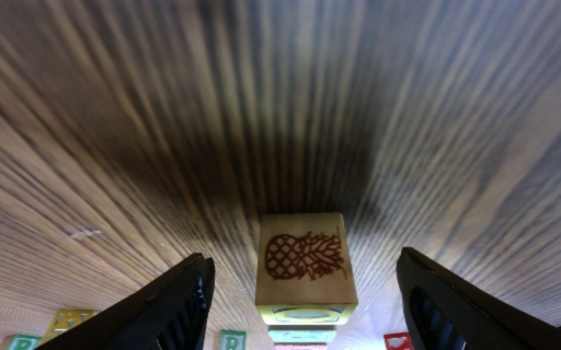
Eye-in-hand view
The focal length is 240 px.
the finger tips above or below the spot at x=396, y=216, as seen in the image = below
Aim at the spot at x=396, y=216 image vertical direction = up
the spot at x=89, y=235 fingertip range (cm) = 9.1
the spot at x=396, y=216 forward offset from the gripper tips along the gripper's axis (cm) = 0.6
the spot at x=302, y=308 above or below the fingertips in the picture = below
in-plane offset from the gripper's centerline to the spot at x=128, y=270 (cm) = left 9.4, down 3.5
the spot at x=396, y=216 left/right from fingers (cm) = right 3.4
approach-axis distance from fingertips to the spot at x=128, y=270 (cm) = 2.6
